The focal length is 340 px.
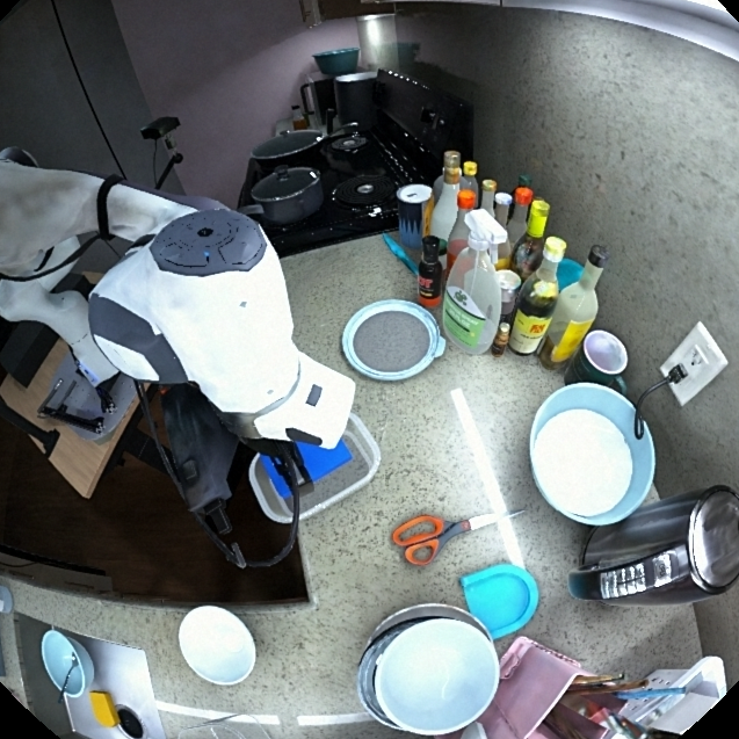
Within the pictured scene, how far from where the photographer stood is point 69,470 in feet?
2.04

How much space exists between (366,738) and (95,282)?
1616 millimetres

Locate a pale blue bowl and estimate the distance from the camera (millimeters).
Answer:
[457, 685], 291 millimeters

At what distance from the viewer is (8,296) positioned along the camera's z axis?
0.41m

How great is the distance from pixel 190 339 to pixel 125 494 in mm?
1823

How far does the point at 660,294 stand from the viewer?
1.192 ft

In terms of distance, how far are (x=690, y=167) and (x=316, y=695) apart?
874 millimetres

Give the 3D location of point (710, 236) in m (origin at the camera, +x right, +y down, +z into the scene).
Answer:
(0.419, -0.155, 0.243)

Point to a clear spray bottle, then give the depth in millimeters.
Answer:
[475, 297], 514 millimeters

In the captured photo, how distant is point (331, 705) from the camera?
0.33 meters

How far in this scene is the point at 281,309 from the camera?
210 millimetres

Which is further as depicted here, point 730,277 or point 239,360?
point 730,277

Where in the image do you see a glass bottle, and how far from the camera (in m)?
(571, 320), 0.461 m

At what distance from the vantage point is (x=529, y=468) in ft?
1.63

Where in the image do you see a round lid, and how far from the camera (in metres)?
(401, 332), 0.667 metres

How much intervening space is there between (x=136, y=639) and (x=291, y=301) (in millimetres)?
792

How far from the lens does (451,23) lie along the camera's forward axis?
55.2cm

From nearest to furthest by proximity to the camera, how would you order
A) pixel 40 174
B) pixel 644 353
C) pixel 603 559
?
pixel 40 174
pixel 603 559
pixel 644 353

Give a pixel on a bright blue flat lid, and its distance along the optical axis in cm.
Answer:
(501, 601), 39.1 cm

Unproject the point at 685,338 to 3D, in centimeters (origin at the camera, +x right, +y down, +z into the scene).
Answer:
(44.5, -3.6, 33.4)

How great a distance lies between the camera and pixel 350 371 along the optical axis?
0.64m

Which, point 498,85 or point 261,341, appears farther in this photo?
point 498,85
